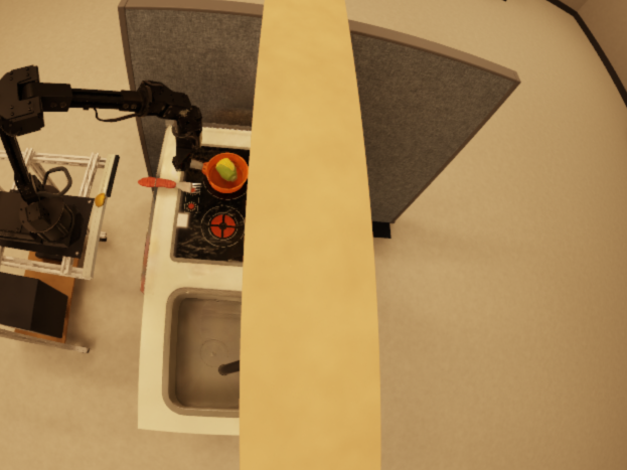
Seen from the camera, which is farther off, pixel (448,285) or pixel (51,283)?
pixel (448,285)
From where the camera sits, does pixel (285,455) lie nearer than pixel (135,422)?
yes
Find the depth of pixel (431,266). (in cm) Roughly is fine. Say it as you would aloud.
one hundred sixty-four centimetres
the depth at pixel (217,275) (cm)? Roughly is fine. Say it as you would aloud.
seventy-one centimetres
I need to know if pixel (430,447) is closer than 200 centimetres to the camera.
yes
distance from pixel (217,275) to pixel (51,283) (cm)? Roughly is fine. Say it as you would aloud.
eighty-eight centimetres
